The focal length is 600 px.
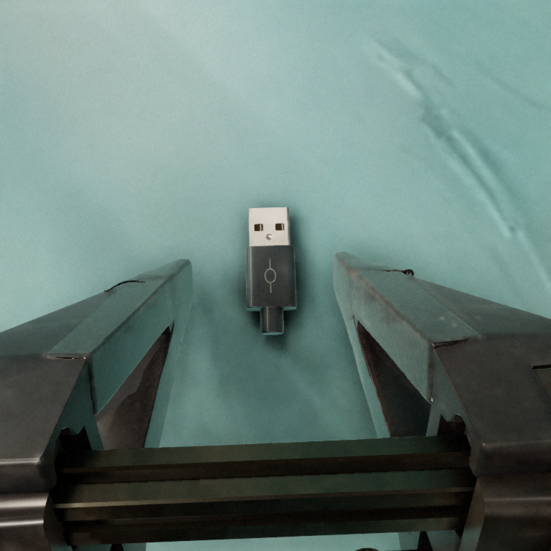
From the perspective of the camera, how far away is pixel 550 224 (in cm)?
18.1

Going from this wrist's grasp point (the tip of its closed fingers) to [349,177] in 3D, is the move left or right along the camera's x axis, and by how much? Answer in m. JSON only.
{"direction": "right", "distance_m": 0.026}

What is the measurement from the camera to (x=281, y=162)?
185mm

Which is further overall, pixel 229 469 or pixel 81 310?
pixel 81 310

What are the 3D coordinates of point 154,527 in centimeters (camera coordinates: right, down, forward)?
(-1.7, 3.6, 8.6)

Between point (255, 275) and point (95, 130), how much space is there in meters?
0.070

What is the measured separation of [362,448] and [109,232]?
118 mm

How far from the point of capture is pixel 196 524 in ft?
0.282

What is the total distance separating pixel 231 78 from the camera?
0.192 meters

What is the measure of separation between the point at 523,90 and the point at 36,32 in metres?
0.159

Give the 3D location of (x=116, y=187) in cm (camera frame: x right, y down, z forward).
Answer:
(-4.9, -2.7, 18.3)

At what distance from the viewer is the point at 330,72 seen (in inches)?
7.57

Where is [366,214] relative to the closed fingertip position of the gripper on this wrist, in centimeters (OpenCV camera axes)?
(3.1, -1.8, 1.8)

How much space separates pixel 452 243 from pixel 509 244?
1.7 centimetres

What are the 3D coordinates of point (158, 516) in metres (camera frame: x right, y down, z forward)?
(-0.016, 0.034, 0.084)

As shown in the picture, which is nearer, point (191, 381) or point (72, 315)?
point (72, 315)

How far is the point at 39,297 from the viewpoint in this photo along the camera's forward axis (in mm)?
175

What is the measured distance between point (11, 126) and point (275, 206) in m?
0.087

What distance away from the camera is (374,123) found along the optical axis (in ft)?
0.618

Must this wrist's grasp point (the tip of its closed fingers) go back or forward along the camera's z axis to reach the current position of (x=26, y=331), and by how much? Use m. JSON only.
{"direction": "back", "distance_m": 0.057}

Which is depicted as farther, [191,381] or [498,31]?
[498,31]

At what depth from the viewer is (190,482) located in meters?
0.084

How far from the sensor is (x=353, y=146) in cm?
18.7

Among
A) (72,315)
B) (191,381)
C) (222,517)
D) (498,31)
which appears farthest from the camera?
(498,31)

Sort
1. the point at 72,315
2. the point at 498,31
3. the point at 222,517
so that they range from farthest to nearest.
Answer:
the point at 498,31, the point at 72,315, the point at 222,517

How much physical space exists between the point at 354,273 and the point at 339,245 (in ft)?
0.131

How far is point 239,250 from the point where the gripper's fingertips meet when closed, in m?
0.018
